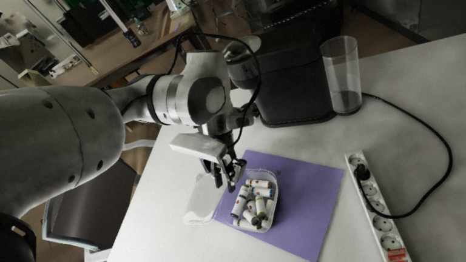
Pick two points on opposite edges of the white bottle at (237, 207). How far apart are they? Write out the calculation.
True size ≈ 6.7 cm
Edge pixels: (233, 217), (243, 195)
Size in pixels = √((243 - 233)² + (217 - 195)²) = 24 px
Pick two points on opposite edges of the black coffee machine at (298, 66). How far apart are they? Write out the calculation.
True size ≈ 31.8 cm
Edge pixels: (288, 25), (314, 123)
Size in pixels = √((314 - 288)² + (123 - 25)²) = 101 px
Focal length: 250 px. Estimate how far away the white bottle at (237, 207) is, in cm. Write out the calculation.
Distance = focal length × true size / size in pixels = 250 × 6.7 / 24 = 69.8 cm
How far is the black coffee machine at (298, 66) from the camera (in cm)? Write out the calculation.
Distance = focal length × true size / size in pixels = 250 × 31.8 / 101 = 78.7 cm
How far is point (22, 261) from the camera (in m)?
0.159
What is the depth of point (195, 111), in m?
0.440
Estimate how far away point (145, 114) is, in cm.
48.0
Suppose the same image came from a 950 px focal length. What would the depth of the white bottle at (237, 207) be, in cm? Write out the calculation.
Distance = focal length × true size / size in pixels = 950 × 6.7 / 24 = 265.2 cm
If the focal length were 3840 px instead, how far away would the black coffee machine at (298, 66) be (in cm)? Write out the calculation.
Distance = focal length × true size / size in pixels = 3840 × 31.8 / 101 = 1209.0 cm
